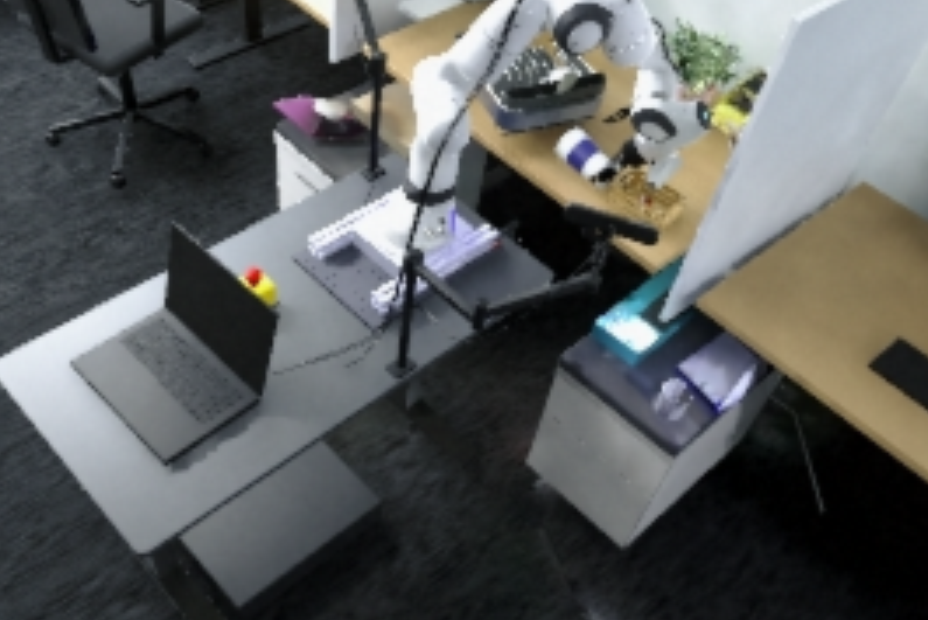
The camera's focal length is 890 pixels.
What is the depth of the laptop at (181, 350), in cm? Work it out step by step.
Actual size ≈ 39.3 cm
Edge pixels: (121, 419), (244, 280)
Size in pixels = √((244 − 121)² + (419 − 280)²) = 186 px
Distance = focal length × actual size / size in pixels = 890 × 39.3 / 186 = 188.0 cm
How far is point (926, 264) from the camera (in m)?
2.258
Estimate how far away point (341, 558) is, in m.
2.503
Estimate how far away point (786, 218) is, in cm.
231.6
